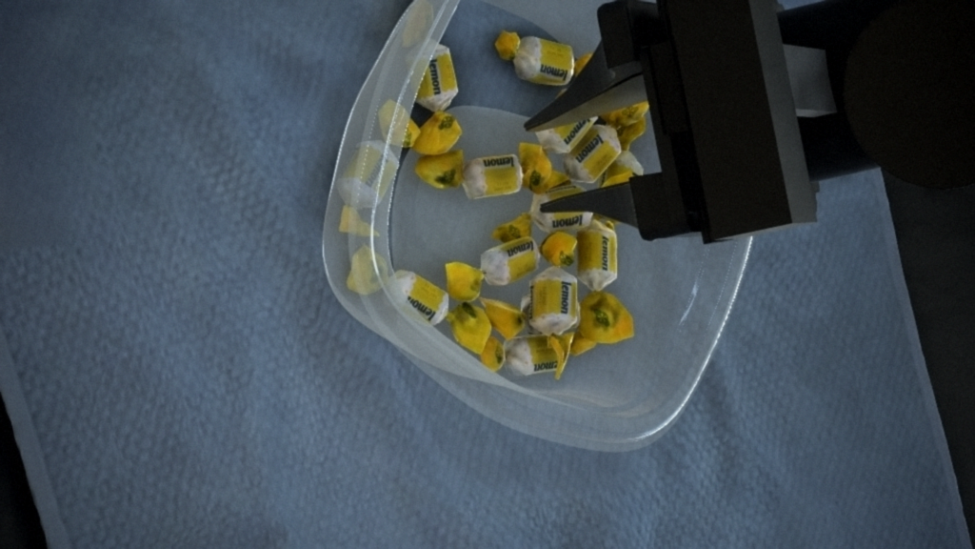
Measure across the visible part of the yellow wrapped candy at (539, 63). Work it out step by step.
Physical size ≈ 1.6 cm
Endpoints: (535, 82), (546, 40)
Size in the image = √((546 - 535)² + (82 - 40)²) = 43 px
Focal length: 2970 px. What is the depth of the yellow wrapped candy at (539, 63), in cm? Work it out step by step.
Distance from the camera = focal length × physical size / size in the image = 2970 × 1.6 / 43 = 110.5 cm
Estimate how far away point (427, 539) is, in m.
1.073
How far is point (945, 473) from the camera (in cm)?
123.6
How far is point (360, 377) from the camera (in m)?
1.057
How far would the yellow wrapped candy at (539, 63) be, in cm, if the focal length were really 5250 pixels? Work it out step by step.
Distance from the camera = focal length × physical size / size in the image = 5250 × 1.6 / 43 = 195.3 cm
